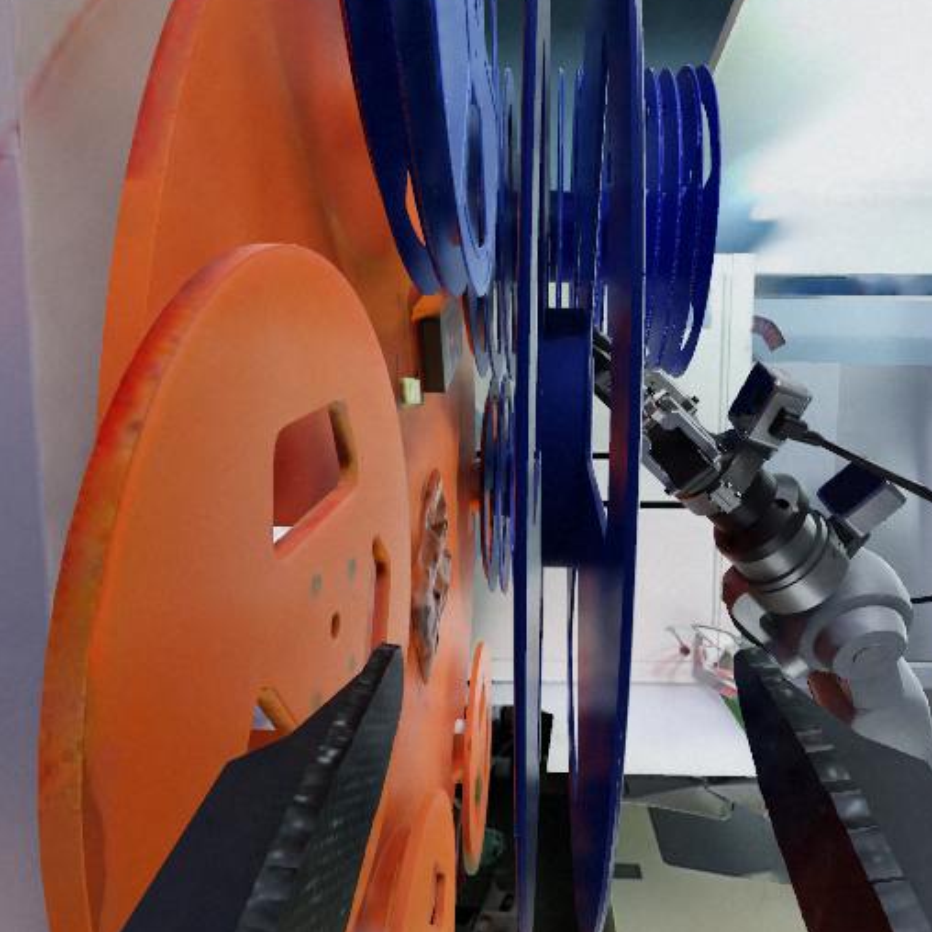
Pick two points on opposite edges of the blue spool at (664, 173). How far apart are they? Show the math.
Real span ≈ 29.1 cm
Endpoints: (660, 357), (667, 68)
Span in pixels = √((667 − 660)² + (357 − 68)²) = 289 px
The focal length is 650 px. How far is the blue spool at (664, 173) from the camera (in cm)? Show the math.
Distance = focal length × real span ÷ span in pixels = 650 × 29.1 ÷ 289 = 65.4 cm
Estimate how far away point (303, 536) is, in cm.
22.3
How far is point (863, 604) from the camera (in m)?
0.45
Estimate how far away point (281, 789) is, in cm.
7.2
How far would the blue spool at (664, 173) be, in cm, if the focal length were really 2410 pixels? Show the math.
Distance = focal length × real span ÷ span in pixels = 2410 × 29.1 ÷ 289 = 242.7 cm
